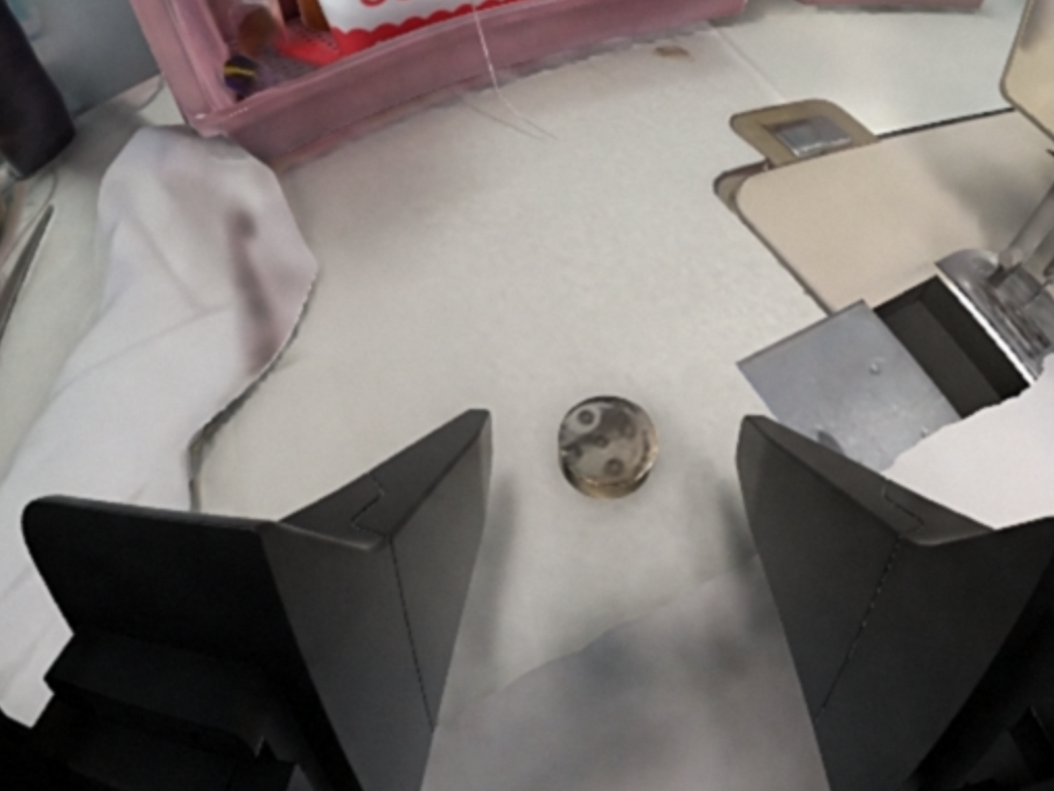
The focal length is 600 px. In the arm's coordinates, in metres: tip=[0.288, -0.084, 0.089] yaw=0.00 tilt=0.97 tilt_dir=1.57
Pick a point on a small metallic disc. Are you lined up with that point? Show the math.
Small metallic disc: at (606, 428)
Going straight down, the gripper lands at: (610, 470)
Error right in the picture ≈ -0.001 m
Error up in the picture ≈ 0.009 m
Picture right, in the arm's axes = (cos(yaw), sin(yaw)) = (cos(0.00), sin(0.00)) = (1.000, 0.000)
Picture up, in the arm's axes = (-sin(yaw), cos(yaw)) = (0.000, 1.000)
Move = error right × picture right + error up × picture up = -0.001 × (1.000, 0.000) + 0.009 × (0.000, 1.000) = (-0.001, 0.009) m
Target = tip + move = (0.288, -0.084) + (-0.001, 0.009) = (0.287, -0.075) m
Length of the move = √((-0.001)² + 0.009²) = 0.009 m
Lined up (within 0.02 m)? 0.009 < 0.02, so yes
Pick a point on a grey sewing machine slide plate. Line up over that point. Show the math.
Grey sewing machine slide plate: at (830, 383)
Going straight down, the gripper lands at: (610, 470)
Error right in the picture ≈ 0.060 m
Error up in the picture ≈ 0.028 m
Picture right, in the arm's axes = (cos(yaw), sin(yaw)) = (cos(0.00), sin(0.00)) = (1.000, 0.000)
Picture up, in the arm's axes = (-sin(yaw), cos(yaw)) = (0.000, 1.000)
Move = error right × picture right + error up × picture up = 0.060 × (1.000, 0.000) + 0.028 × (0.000, 1.000) = (0.060, 0.028) m
Target = tip + move = (0.288, -0.084) + (0.060, 0.028) = (0.348, -0.056) m
Length of the move = √(0.060² + 0.028²) = 0.066 m
Lined up already (within 0.02 m)? 0.066 ≥ 0.02, so no
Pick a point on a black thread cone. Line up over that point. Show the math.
Black thread cone: at (13, 100)
Going straight down, the gripper lands at: (610, 470)
Error right in the picture ≈ -0.268 m
Error up in the picture ≈ 0.150 m
Picture right, in the arm's axes = (cos(yaw), sin(yaw)) = (cos(0.00), sin(0.00)) = (1.000, 0.000)
Picture up, in the arm's axes = (-sin(yaw), cos(yaw)) = (0.000, 1.000)
Move = error right × picture right + error up × picture up = -0.268 × (1.000, 0.000) + 0.150 × (0.000, 1.000) = (-0.268, 0.150) m
Target = tip + move = (0.288, -0.084) + (-0.268, 0.150) = (0.020, 0.066) m
Length of the move = √((-0.268)² + 0.150²) = 0.307 m
Lined up already (within 0.02 m)? 0.307 ≥ 0.02, so no
